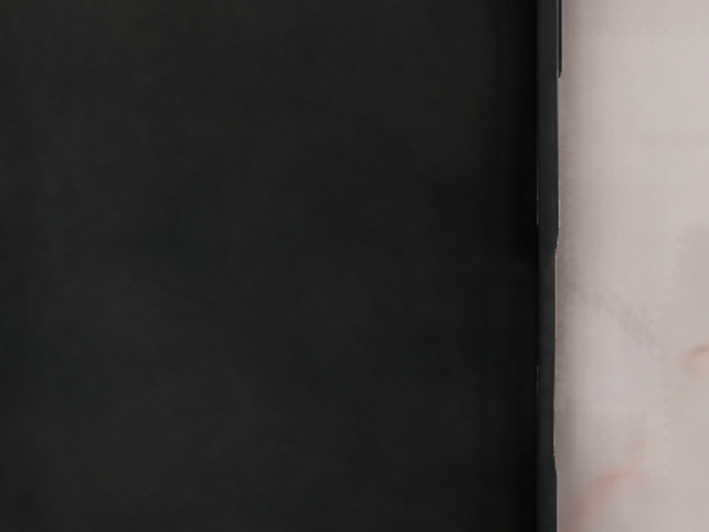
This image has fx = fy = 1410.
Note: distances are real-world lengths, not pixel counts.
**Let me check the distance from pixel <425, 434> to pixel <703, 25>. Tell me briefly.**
Just about 2 in.

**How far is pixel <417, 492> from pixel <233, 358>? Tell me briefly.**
About 1 in, straight-line.

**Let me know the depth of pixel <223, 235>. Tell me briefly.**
Maybe 7 in.

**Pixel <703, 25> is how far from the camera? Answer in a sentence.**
It's roughly 6 in from the lens.

